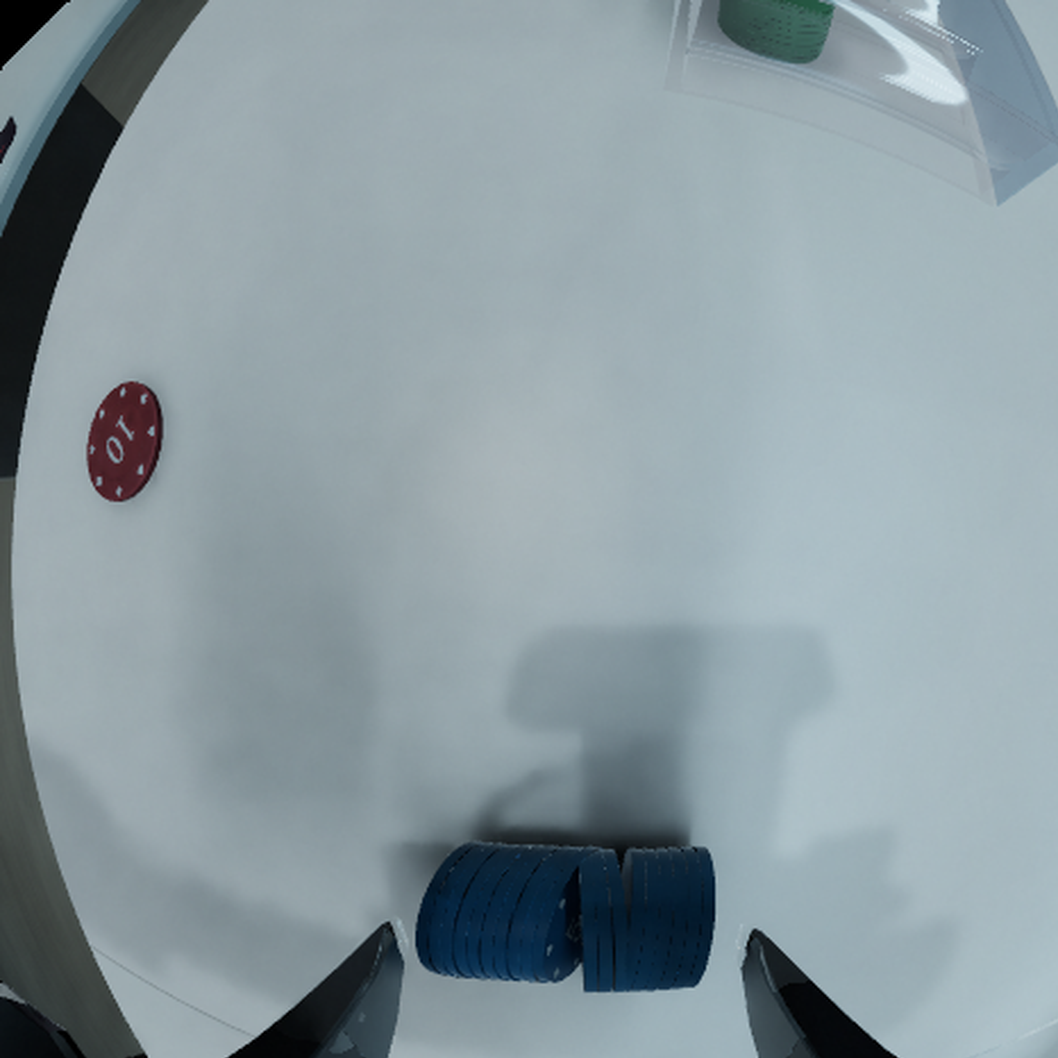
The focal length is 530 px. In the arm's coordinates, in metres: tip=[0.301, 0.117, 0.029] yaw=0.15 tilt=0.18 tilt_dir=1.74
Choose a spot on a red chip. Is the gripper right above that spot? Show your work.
Red chip: pixel (123, 448)
Where the gripper would land: (575, 903)
Error right in the image ≈ -0.142 m
Error up in the image ≈ 0.119 m
Image right, in the arm's axes = (cos(yaw), sin(yaw)) = (cos(0.15), sin(0.15)) = (0.989, 0.149)
Image up, in the arm's axes = (-sin(yaw), cos(yaw)) = (-0.149, 0.989)
Move = error right × image right + error up × image up = -0.142 × (0.989, 0.149) + 0.119 × (-0.149, 0.989) = (-0.158, 0.097) m
New position = tip + move = (0.301, 0.117) + (-0.158, 0.097) = (0.143, 0.214) m
Length of the move = √((-0.158)² + 0.097²) = 0.185 m
Lined up (within 0.02 m)? 0.185 ≥ 0.02, so no
